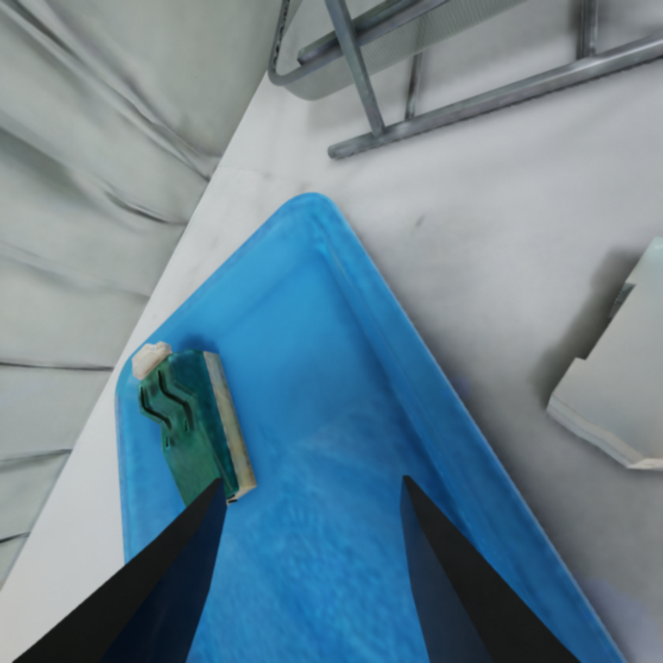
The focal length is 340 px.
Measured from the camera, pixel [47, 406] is 35.6 cm away.
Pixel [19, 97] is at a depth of 25.4 cm.
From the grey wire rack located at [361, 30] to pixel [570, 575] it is 25.1 cm.
